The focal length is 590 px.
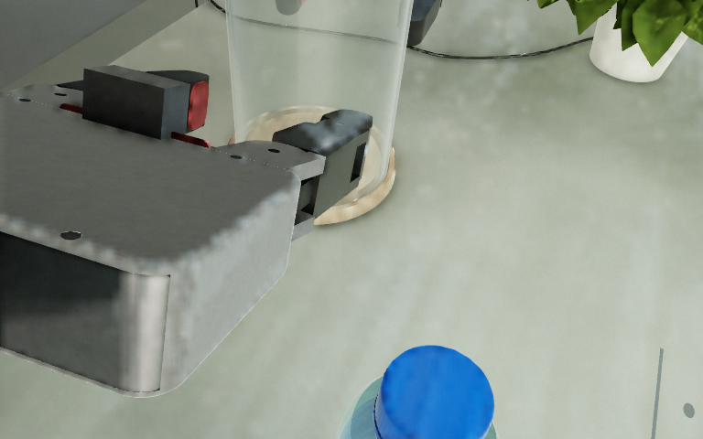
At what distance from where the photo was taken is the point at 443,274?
515 millimetres

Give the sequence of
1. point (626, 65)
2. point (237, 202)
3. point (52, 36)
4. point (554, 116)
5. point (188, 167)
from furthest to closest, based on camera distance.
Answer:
point (52, 36), point (626, 65), point (554, 116), point (188, 167), point (237, 202)

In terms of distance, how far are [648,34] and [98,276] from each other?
58.9 centimetres

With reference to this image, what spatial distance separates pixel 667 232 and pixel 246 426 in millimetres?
432

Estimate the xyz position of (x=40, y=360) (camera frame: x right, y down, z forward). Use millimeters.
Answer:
(-93, 42, 177)

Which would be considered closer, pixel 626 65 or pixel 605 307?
pixel 605 307

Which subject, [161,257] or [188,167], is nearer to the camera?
[161,257]

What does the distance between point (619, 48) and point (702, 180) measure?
211mm

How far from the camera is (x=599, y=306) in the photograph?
50.3 centimetres

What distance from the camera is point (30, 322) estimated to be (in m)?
0.17

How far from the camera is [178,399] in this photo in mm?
416

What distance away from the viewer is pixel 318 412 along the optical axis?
416mm

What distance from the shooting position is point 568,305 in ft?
1.65

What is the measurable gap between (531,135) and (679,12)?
7.20 inches

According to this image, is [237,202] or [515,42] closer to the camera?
[237,202]

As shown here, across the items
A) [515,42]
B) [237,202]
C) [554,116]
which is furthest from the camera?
[515,42]

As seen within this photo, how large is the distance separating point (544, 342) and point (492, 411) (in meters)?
0.29

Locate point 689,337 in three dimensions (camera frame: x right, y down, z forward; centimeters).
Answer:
(27.7, 9.7, 48.7)

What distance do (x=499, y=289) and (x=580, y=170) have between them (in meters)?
0.20

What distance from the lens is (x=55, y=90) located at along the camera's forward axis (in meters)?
0.32

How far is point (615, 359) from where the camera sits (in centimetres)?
46.6

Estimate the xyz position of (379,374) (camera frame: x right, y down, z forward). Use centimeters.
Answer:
(2.1, 11.5, 44.1)

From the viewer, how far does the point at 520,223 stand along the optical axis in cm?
56.7
